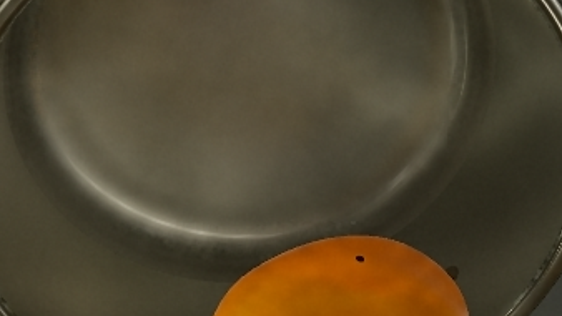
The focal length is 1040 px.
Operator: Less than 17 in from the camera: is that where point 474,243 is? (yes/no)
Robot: Yes
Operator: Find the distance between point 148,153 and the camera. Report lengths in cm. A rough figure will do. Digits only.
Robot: 27
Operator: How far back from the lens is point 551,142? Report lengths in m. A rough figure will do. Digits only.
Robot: 0.23
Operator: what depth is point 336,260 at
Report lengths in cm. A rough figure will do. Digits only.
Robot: 14
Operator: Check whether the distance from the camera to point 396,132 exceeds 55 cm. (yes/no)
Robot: No
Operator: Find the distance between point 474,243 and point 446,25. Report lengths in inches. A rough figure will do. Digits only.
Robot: 2
